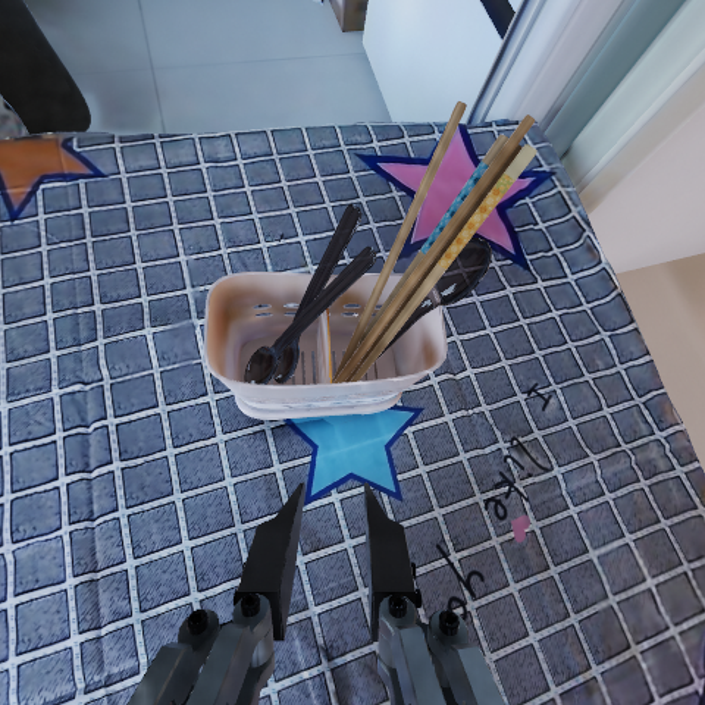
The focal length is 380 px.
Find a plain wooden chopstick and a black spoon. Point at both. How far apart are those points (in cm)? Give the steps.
Plain wooden chopstick: pixel (454, 116), depth ≈ 21.8 cm
Black spoon: pixel (268, 357), depth ≈ 33.5 cm
Gap across the image ≈ 19.4 cm
Depth gap = 33.5 − 21.8 = 11.7 cm
Straight-line distance = √(gap across the image² + depth gap²) = √(19.4² + 11.7²) = 22.7 cm
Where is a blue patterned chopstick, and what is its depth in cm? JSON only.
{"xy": [469, 188], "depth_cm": 23.7}
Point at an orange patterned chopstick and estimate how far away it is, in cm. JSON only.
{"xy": [475, 219], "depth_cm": 23.3}
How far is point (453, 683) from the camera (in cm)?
8.7
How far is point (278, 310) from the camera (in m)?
0.319
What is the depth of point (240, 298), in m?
0.289
